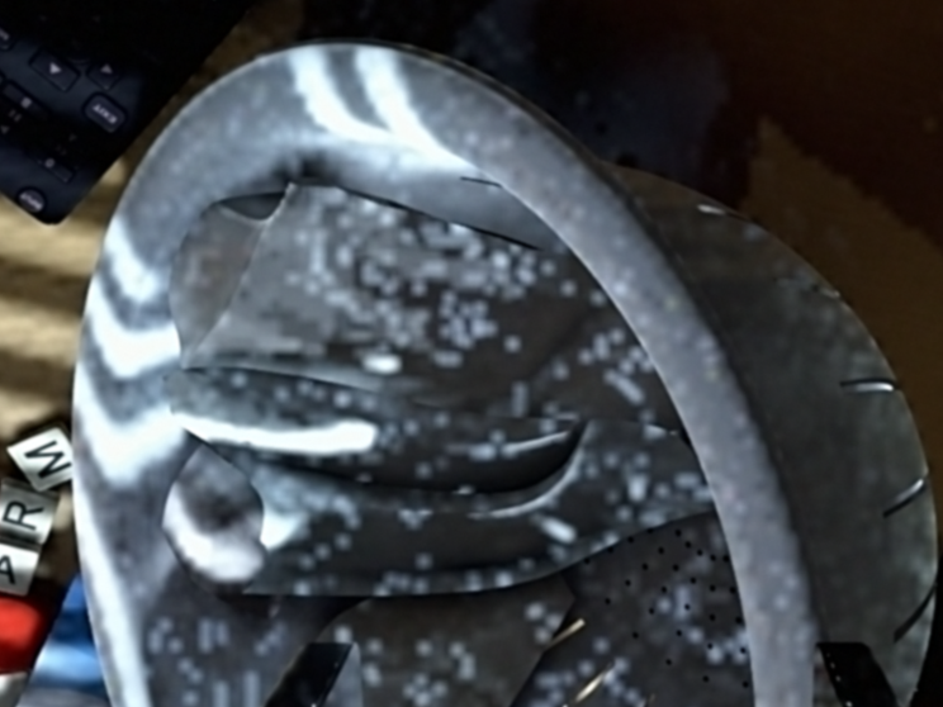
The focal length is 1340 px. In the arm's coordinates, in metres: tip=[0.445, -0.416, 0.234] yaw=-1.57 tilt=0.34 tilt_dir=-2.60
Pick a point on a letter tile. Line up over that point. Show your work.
Letter tile: at (9, 568)
Spot straight below the gripper: (453, 188)
Gap right in the picture ≈ -0.150 m
Gap up in the picture ≈ -0.133 m
Picture right, in the arm's axes = (cos(yaw), sin(yaw)) = (cos(-1.57), sin(-1.57)) = (0.001, -1.000)
Picture up, in the arm's axes = (-sin(yaw), cos(yaw)) = (1.000, 0.001)
Move = gap right * picture right + gap up * picture up = -0.150 * (0.001, -1.000) + (-0.133) * (1.000, 0.001) = (-0.133, 0.150) m
Goal = tip + move = (0.445, -0.416) + (-0.133, 0.150) = (0.312, -0.266) m
Distance to move = sqrt((-0.133)^2 + 0.150^2) = 0.200 m
Already lined up (within 0.02 m)? 0.200 >= 0.02, so no
